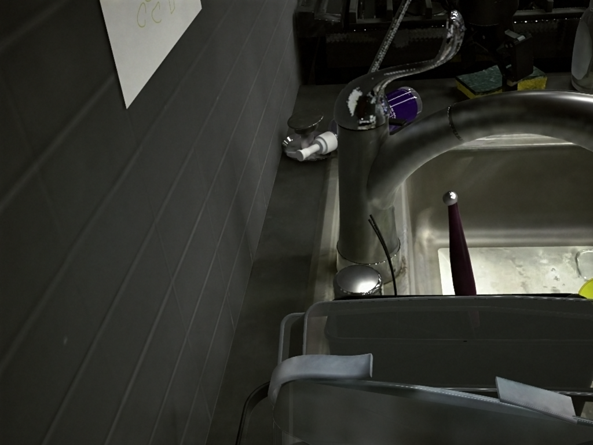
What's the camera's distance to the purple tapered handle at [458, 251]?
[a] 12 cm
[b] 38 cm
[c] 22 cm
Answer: b
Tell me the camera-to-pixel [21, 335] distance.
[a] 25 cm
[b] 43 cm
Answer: a
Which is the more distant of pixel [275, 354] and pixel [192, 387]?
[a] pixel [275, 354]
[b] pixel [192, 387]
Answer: a
